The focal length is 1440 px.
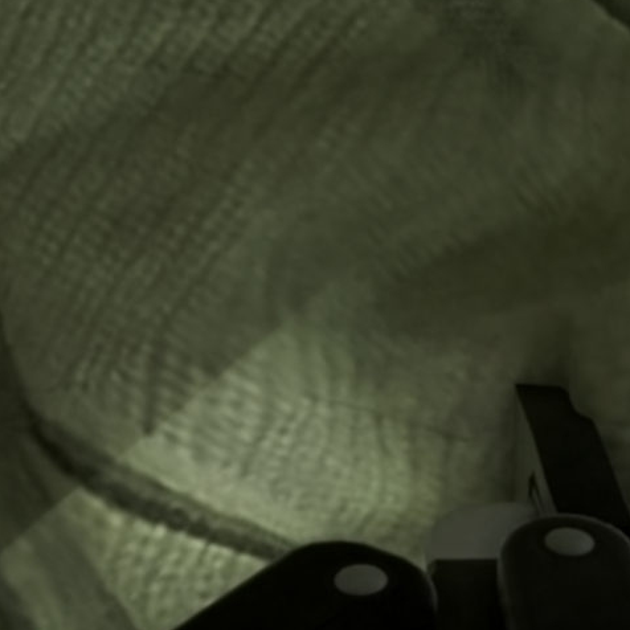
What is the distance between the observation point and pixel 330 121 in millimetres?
173

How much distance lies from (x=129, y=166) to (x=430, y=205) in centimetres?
3.8

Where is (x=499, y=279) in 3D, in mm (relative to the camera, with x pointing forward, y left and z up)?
(165, -21, 4)

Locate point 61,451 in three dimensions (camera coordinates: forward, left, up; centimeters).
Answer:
(16.9, 3.0, -1.6)

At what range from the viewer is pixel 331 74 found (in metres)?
0.175

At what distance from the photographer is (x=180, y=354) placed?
16.5cm

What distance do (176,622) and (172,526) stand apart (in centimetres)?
1.4

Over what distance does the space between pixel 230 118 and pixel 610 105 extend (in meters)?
0.047

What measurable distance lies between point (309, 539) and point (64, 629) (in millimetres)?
31

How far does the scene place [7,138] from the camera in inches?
7.12

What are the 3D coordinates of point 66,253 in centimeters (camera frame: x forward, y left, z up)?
(17.6, 3.0, 0.8)

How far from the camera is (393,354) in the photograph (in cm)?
16.5

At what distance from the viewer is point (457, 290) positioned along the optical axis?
165 millimetres

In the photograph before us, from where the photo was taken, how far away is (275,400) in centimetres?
16.5

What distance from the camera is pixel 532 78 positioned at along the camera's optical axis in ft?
0.579

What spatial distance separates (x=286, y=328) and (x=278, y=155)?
0.023m

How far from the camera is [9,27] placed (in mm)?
179

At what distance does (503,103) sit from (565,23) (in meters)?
0.021
